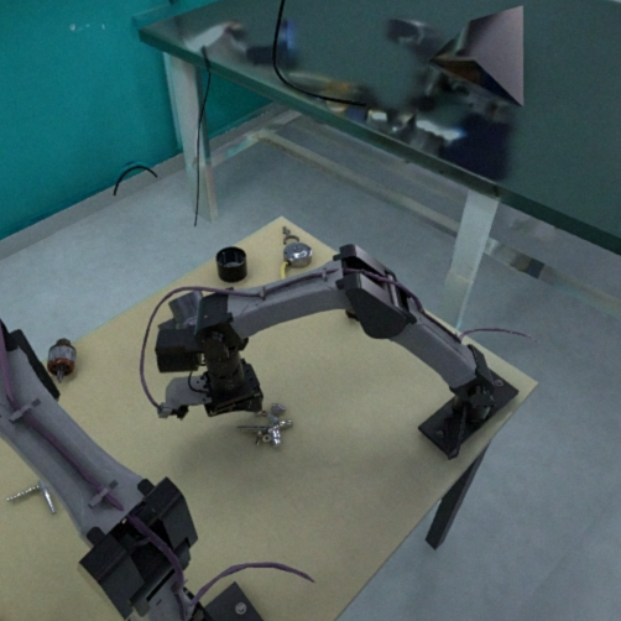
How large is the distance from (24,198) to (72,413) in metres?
1.67

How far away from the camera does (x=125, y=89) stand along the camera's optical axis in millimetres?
2499

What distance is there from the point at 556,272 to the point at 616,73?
0.72 m

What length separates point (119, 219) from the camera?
269.0cm

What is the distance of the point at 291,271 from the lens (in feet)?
4.51

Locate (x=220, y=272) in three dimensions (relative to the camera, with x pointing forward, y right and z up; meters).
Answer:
(1.327, -0.207, 0.088)

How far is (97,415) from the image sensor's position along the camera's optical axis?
1.10 m

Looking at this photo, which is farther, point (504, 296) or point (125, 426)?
point (504, 296)

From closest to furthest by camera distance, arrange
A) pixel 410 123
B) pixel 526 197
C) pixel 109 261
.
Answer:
pixel 526 197
pixel 410 123
pixel 109 261

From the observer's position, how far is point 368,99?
1.85m

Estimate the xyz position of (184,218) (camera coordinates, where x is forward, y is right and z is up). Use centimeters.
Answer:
(270.5, -59.2, 43.6)

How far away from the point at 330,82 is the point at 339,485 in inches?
55.58

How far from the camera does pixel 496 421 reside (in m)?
1.11

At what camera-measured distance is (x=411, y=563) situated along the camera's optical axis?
1670 millimetres

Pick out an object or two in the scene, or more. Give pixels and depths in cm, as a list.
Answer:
- glossy-topped bench (594,161): 162.7 cm
- black cup (233,259): 136.9 cm

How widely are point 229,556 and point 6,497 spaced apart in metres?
0.40

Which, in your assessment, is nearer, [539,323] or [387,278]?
[387,278]

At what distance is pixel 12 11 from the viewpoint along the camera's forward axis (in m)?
2.01
